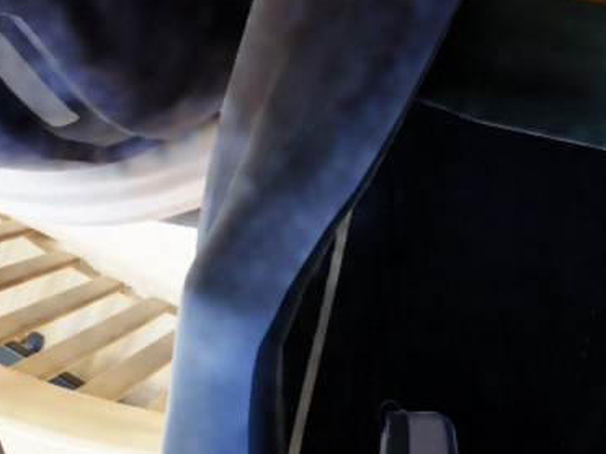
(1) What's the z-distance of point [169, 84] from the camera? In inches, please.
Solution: ~4.4 in
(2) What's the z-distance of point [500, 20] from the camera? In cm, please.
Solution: ~7.2 cm
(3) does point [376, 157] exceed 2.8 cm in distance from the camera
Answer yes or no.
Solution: Yes
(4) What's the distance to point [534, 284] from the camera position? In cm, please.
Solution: ~15.0 cm
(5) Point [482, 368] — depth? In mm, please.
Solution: ~152 mm
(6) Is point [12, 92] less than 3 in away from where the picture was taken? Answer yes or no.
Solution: No
